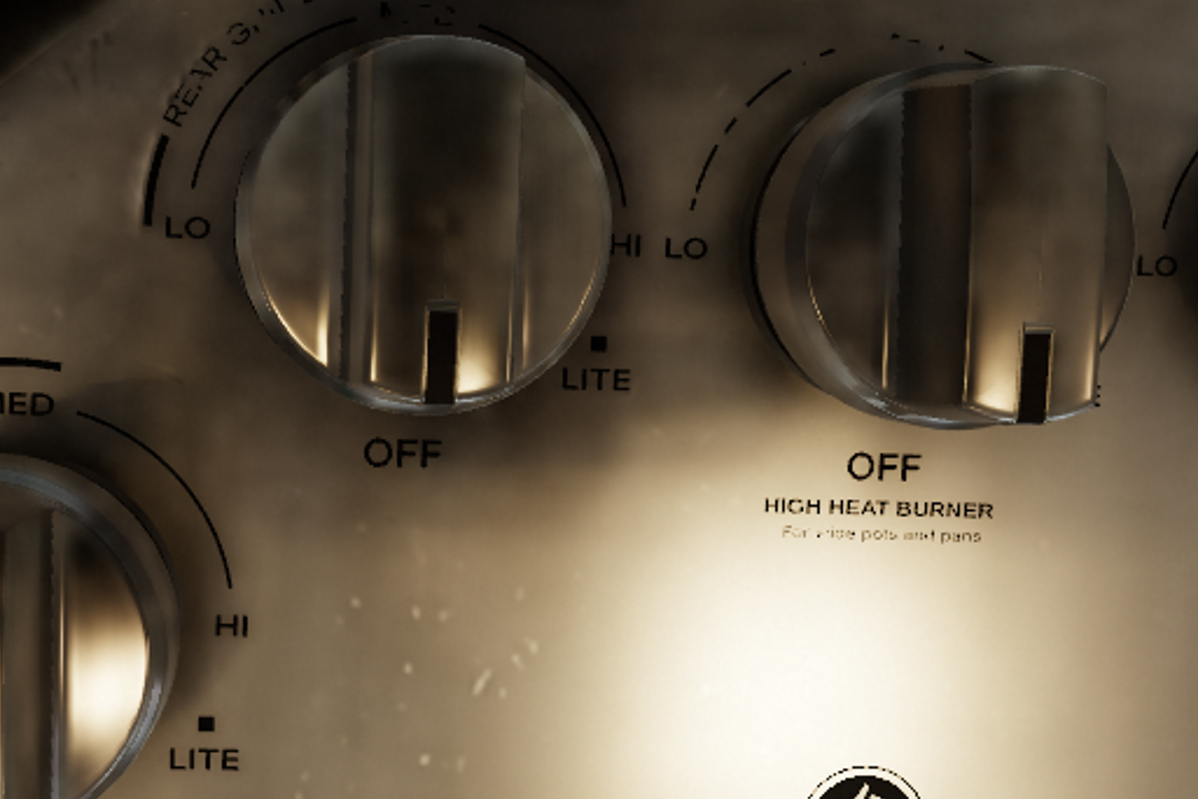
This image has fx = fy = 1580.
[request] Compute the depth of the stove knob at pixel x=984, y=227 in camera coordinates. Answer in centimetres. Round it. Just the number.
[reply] 16
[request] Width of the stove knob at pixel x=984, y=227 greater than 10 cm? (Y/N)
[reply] N
